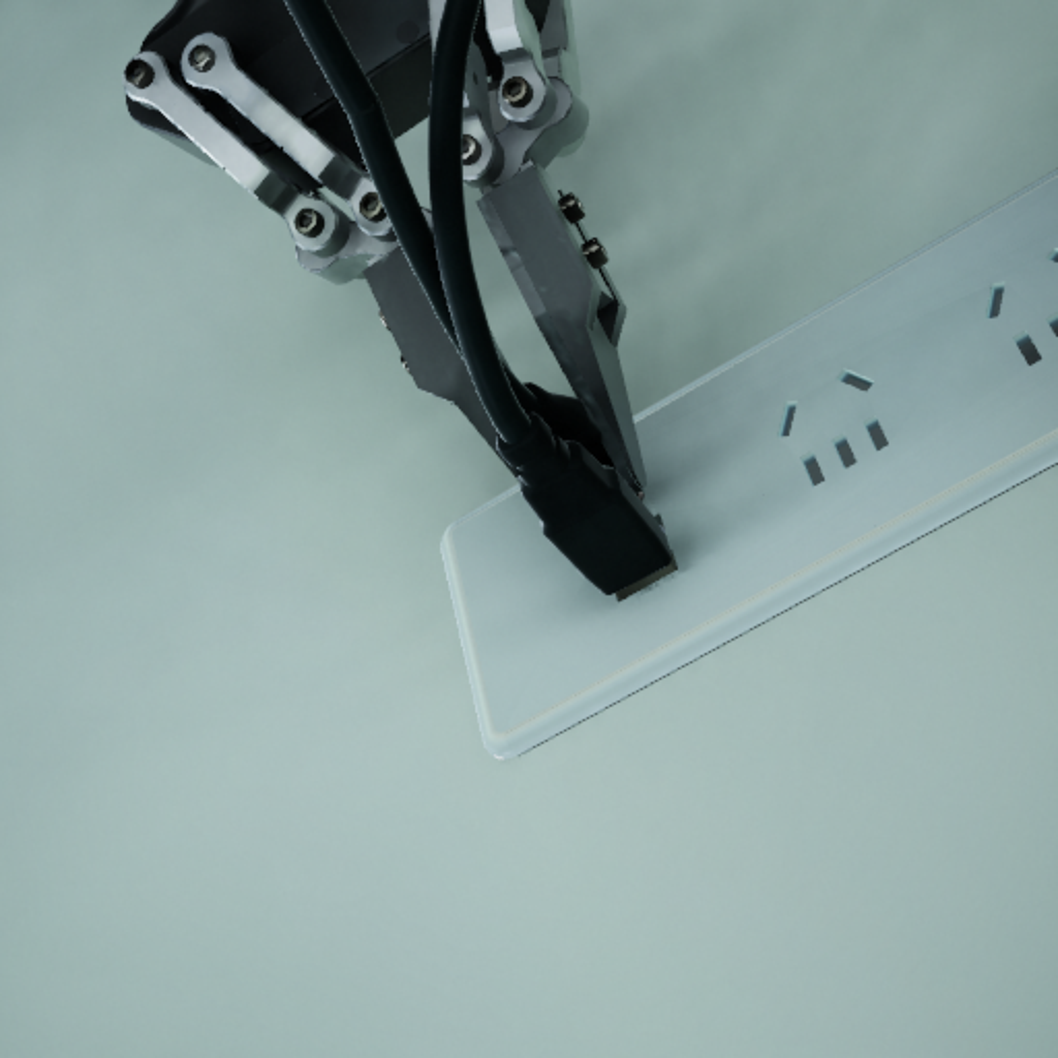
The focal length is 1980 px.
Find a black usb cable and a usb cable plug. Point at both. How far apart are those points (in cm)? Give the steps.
Black usb cable: at (451, 259), depth ≈ 31.3 cm
Usb cable plug: at (581, 490), depth ≈ 33.4 cm
Difference across the image ≈ 4.2 cm
Depth difference = 33.4 - 31.3 = 2.1 cm
Total distance = √(difference across the image² + depth difference²) = √(4.2² + 2.1²) = 4.7 cm
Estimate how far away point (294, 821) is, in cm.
37.5
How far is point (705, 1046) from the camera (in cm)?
30.1
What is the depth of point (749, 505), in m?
0.353
